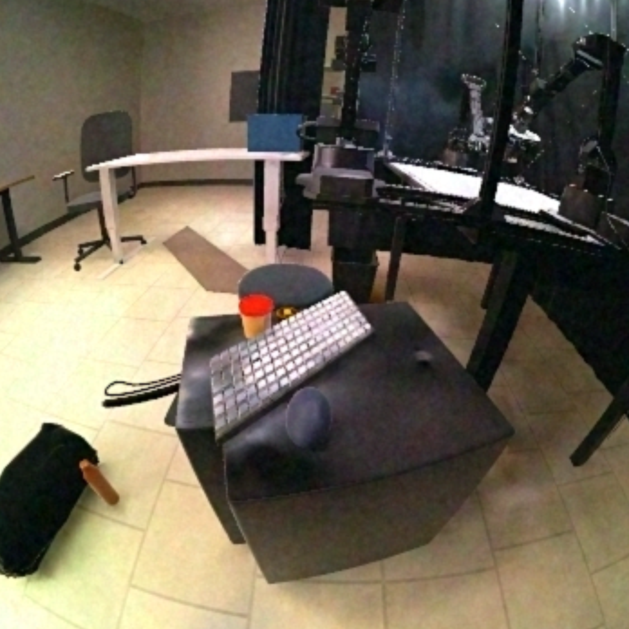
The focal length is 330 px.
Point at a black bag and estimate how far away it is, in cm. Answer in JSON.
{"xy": [55, 485], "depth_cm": 53.2}
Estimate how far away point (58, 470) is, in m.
0.56
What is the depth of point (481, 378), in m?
0.64
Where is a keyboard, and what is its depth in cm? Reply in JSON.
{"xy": [241, 376], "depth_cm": 46.6}
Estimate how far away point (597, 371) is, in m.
0.95
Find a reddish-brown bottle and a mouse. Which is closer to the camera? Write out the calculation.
Reddish-brown bottle: pixel (96, 483), depth ≈ 59.5 cm
Mouse: pixel (315, 411), depth ≈ 41.3 cm
Depths: 41.3 < 59.5
Closer: mouse
